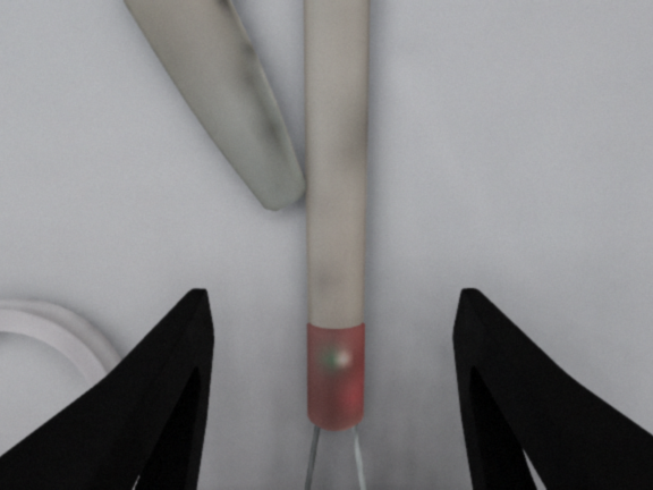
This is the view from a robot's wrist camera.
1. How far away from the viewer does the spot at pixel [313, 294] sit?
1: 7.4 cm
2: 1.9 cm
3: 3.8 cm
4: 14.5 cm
4
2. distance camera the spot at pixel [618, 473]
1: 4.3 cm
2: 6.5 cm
2
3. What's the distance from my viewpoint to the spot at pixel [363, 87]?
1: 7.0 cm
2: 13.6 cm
2
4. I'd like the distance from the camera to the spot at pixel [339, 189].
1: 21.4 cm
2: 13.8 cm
2
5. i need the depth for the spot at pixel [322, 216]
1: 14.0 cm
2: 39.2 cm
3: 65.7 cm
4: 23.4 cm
1
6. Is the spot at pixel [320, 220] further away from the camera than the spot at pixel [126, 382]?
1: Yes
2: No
1
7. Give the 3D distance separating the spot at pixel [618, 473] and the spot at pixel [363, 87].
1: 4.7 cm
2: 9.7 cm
2
